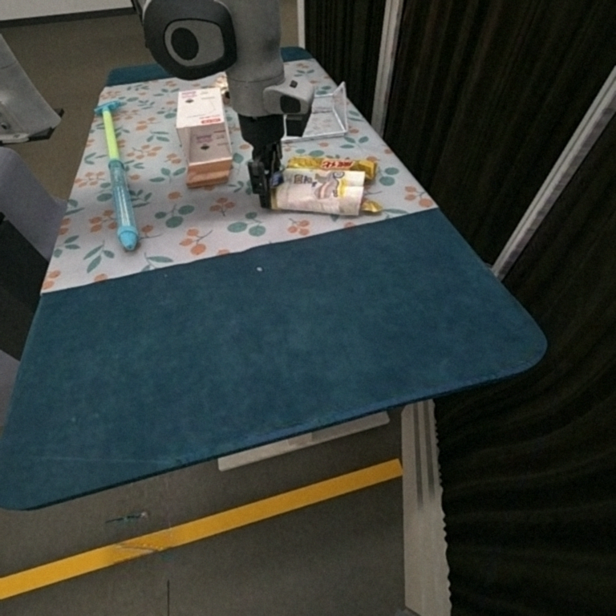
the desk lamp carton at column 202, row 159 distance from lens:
752 millimetres
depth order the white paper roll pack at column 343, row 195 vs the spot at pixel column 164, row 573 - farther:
the spot at pixel column 164, row 573
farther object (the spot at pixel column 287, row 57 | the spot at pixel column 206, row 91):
the spot at pixel column 287, row 57
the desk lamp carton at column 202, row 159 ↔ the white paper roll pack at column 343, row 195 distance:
382 millimetres
